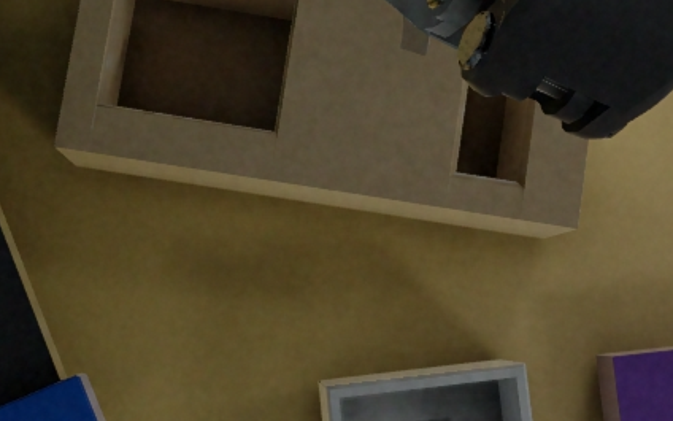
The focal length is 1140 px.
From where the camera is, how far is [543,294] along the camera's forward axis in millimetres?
365

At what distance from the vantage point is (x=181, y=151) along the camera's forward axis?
0.320 m

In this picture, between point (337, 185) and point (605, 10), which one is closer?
point (605, 10)

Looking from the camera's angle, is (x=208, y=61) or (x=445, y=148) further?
(x=208, y=61)

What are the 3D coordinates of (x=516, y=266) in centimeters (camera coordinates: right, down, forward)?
(5.8, 1.8, 36.5)

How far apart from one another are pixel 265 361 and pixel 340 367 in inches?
0.92

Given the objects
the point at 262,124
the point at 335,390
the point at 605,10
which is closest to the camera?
the point at 605,10

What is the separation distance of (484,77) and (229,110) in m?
0.223

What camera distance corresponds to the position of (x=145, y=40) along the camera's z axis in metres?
0.357

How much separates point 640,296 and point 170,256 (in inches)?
5.94

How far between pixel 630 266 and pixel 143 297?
0.156 m

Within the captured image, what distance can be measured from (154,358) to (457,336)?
0.095 meters

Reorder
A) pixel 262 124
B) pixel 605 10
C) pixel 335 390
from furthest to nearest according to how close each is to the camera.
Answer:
1. pixel 262 124
2. pixel 335 390
3. pixel 605 10

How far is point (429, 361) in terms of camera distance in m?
0.360

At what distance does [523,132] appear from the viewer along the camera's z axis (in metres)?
0.331

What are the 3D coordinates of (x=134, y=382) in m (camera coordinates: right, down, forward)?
(-0.062, 0.053, 0.353)

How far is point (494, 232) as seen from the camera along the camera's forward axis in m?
0.366

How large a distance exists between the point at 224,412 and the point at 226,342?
2.1 cm

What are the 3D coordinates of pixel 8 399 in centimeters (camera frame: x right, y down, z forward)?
(-8.2, 4.7, 28.7)

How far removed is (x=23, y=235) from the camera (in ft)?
1.164

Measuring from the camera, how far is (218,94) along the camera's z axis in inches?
14.05

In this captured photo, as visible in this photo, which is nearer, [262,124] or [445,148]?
[445,148]

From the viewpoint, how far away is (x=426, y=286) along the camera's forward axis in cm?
36.2
